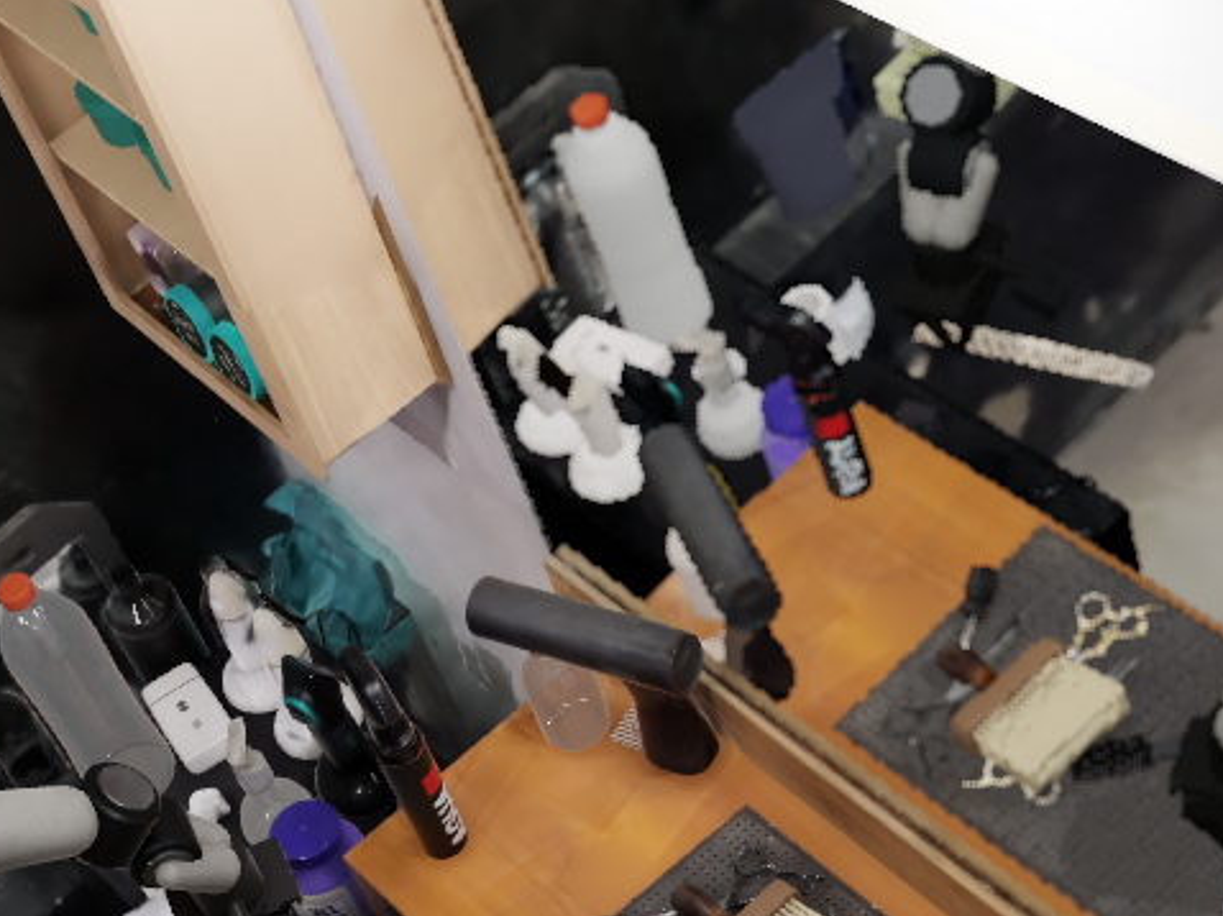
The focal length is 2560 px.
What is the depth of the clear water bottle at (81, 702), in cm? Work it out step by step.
Real size ≈ 8.2 cm
Endpoints: (49, 723), (122, 676)
Size in the image = sqrt((122 - 49)^2 + (723 - 676)^2) = 87 px
Distance = focal length * real size / size in the image = 2560 * 8.2 / 87 = 241.3 cm
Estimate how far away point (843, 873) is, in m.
2.020
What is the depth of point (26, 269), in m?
2.382
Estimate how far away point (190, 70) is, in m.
1.807
